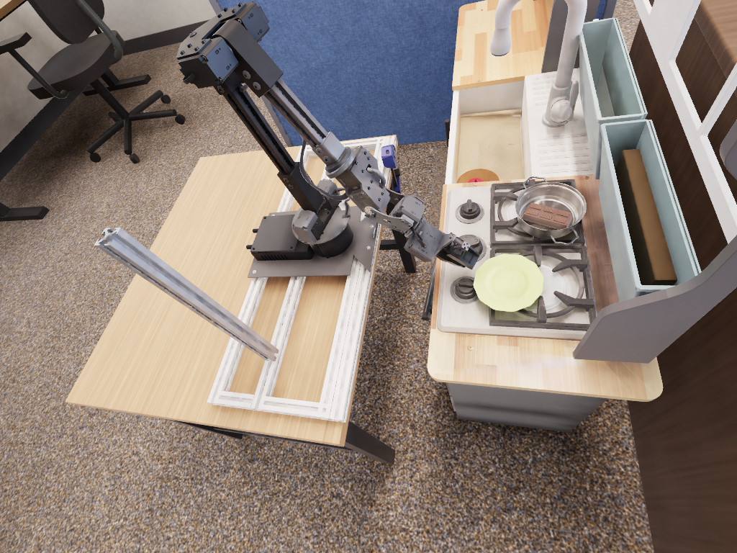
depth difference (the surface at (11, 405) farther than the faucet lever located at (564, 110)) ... 75.5 centimeters
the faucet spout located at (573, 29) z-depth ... 58.2 centimeters
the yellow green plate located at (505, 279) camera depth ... 54.3 centimeters
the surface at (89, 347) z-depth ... 147.3 centimeters
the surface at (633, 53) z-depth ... 88.6 centimeters
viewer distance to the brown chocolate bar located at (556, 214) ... 56.5 centimeters
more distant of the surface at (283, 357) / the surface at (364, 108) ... the surface at (364, 108)
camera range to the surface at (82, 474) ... 118.5 centimeters
